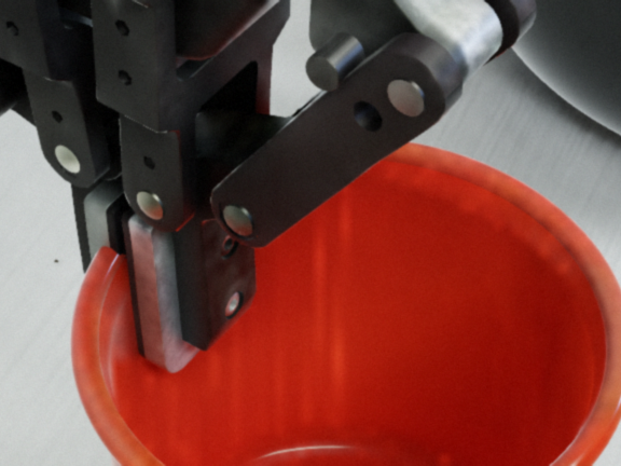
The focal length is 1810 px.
Farther one, the spot at pixel column 495, row 365 or the spot at pixel column 50, row 15?
(a) the spot at pixel column 495, row 365
(b) the spot at pixel column 50, row 15
a
Farther one, the spot at pixel column 263, row 371 or the spot at pixel column 105, row 50?
(a) the spot at pixel column 263, row 371
(b) the spot at pixel column 105, row 50
a
Please tell me the depth of the spot at pixel column 366, row 255 as seen from the camera.
(a) 0.20 m
(b) 0.12 m
(c) 0.34 m
c
From this vantage point, how far off is the spot at pixel column 366, row 268?
(a) 0.24 m
(b) 0.34 m
(c) 0.48 m
(d) 0.68 m
b
Estimate how far the spot at pixel column 263, row 371 lies from the spot at pixel column 50, row 15 in the physical scene.
(a) 0.11 m
(b) 0.23 m
a
Find the depth of the spot at pixel column 110, row 316.
(a) 0.15 m
(b) 0.30 m
b
